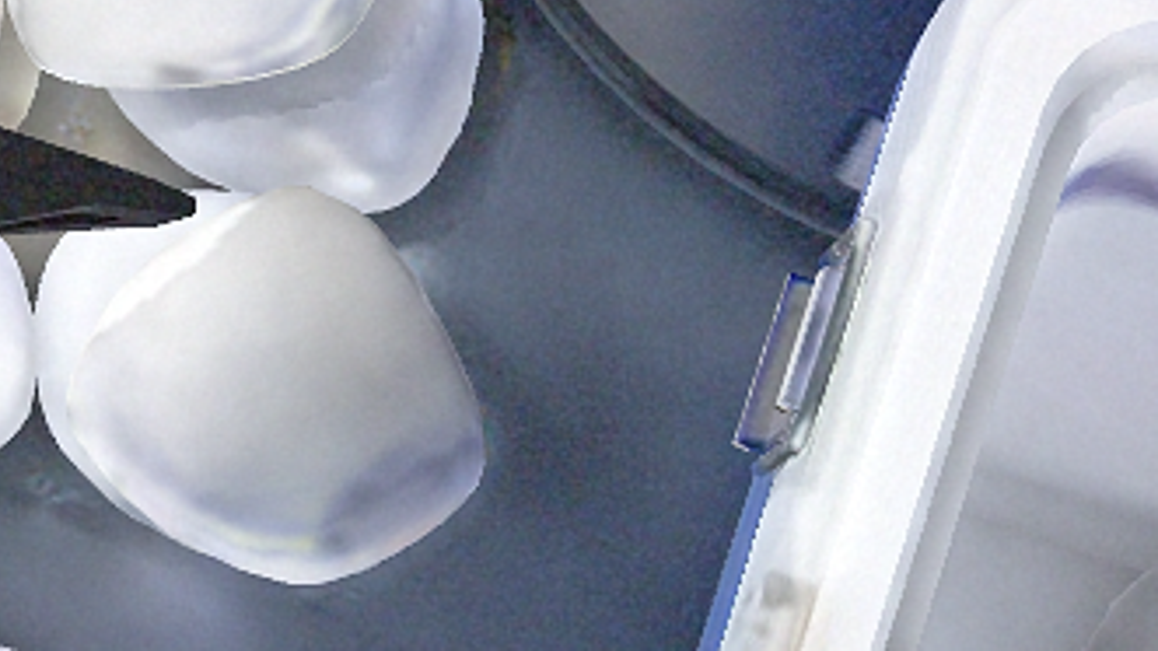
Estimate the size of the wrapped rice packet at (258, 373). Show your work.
Real size ≈ 9.6 cm
Opposite edges: (164, 247), (395, 555)
Apparent size = √((395 - 164)² + (555 - 247)²) = 385 px
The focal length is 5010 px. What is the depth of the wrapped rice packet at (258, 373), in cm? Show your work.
Distance = focal length × real size / apparent size = 5010 × 9.6 / 385 = 124.9 cm
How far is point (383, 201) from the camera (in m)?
1.302
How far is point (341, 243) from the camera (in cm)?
124.8
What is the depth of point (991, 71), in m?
0.971
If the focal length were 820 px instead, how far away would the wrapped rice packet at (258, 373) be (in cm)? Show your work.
Distance = focal length × real size / apparent size = 820 × 9.6 / 385 = 20.4 cm
